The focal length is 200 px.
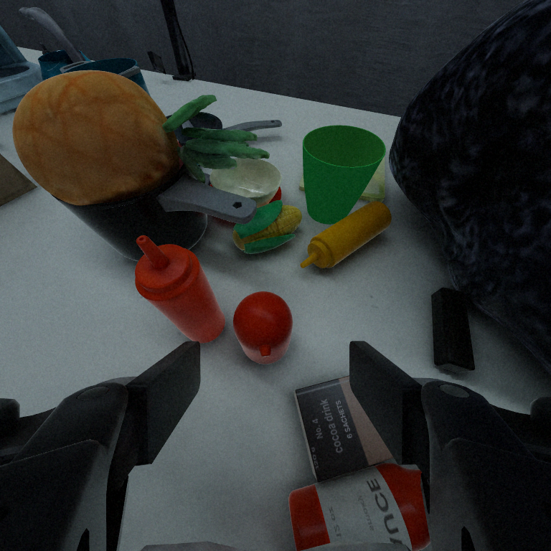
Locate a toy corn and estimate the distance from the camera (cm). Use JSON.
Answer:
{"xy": [276, 215], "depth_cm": 20.2}

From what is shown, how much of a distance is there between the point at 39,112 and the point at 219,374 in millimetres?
199

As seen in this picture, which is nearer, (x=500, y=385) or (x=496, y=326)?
(x=500, y=385)

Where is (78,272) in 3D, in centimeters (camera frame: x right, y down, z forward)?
(-21.2, -0.3, 22.0)

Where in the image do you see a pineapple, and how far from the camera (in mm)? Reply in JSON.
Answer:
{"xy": [83, 161], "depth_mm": 126}

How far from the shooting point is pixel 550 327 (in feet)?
0.410

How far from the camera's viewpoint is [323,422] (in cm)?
13.1

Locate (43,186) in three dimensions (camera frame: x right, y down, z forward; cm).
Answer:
(-15.5, -6.0, 13.6)

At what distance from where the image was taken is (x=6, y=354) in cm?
17.7

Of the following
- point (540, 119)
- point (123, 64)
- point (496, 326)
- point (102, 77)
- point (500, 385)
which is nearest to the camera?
point (540, 119)

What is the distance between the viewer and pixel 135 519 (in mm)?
125

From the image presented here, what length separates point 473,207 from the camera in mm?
157

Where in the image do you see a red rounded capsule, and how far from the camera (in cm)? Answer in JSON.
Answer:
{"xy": [260, 344], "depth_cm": 12.5}

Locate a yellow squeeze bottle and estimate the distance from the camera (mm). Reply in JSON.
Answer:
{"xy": [375, 214], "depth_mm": 209}

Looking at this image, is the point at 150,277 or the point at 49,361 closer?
the point at 150,277

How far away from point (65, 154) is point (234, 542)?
0.249 m

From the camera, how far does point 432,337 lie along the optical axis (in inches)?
6.99

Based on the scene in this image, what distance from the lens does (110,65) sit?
0.358 m

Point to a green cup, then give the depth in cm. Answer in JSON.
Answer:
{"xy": [326, 156], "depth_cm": 23.6}

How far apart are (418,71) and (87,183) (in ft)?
2.432

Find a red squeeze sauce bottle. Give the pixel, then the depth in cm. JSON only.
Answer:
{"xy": [186, 293], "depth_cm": 11.0}

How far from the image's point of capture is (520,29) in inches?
3.85

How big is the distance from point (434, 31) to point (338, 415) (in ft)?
2.501
